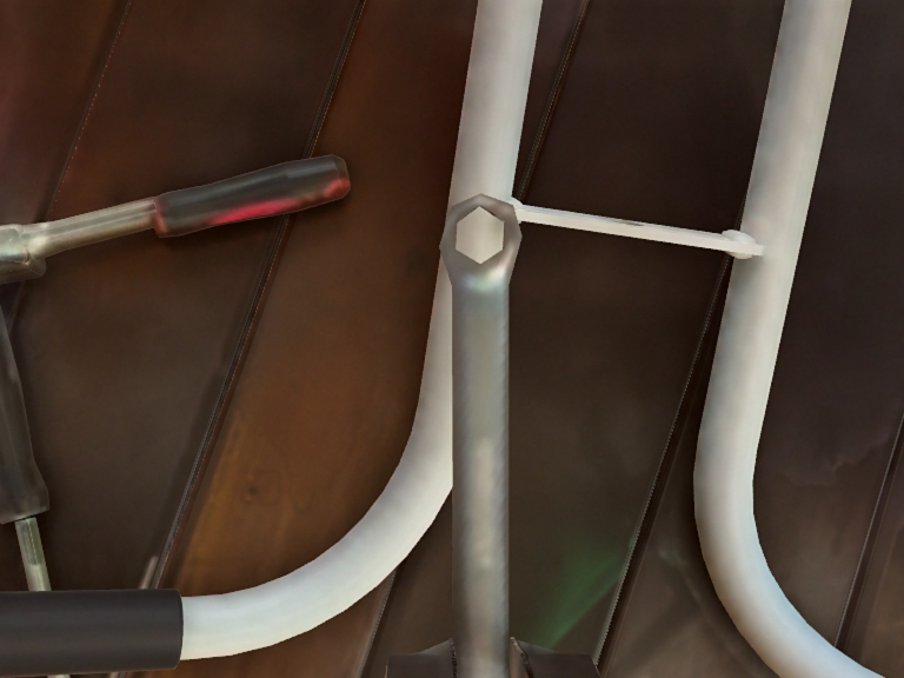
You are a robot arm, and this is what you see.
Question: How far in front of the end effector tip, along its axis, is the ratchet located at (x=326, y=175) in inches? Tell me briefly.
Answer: The ratchet: 6.4 in.

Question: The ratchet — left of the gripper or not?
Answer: yes

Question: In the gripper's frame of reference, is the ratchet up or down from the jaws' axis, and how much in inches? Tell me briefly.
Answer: Target offset 4.5 in up.

